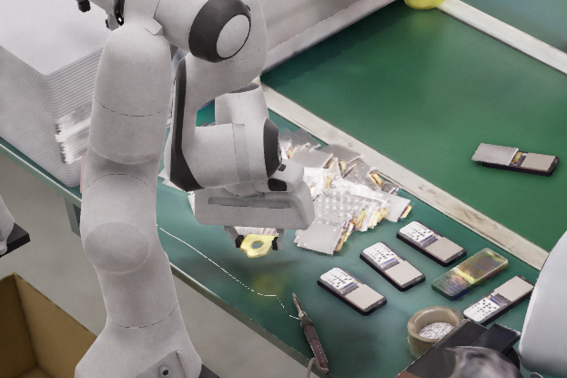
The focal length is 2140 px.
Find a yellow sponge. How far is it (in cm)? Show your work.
Position in the image: (247, 240)
Edges: (240, 245), (272, 247)
Size in the image = √((272 − 240)² + (247 − 245)²) = 32 px
Physical size ≈ 5.5 cm
Distance from the camera = focal length × physical size ÷ size in the image = 2140 × 5.5 ÷ 32 = 367.8 cm
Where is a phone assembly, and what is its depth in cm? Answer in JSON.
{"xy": [388, 267], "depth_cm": 352.4}
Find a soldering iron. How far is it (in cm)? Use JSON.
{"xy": [306, 329], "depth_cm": 340.7}
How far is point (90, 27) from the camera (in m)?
3.816
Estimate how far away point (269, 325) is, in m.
3.453
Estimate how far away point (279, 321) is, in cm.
345.8
